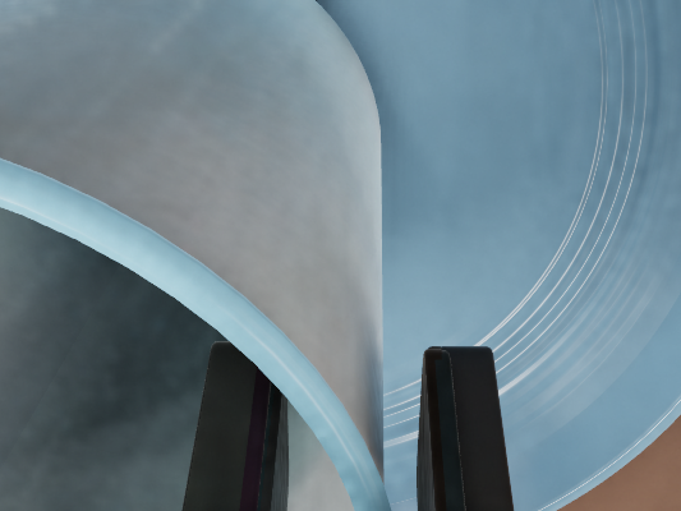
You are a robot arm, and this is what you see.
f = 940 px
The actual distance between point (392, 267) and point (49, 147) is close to 0.109 meters.
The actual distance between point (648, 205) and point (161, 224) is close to 0.107 meters.
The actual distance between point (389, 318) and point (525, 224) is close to 0.035 meters.
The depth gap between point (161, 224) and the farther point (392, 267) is 0.104 meters.
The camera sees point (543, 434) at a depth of 0.183 meters.
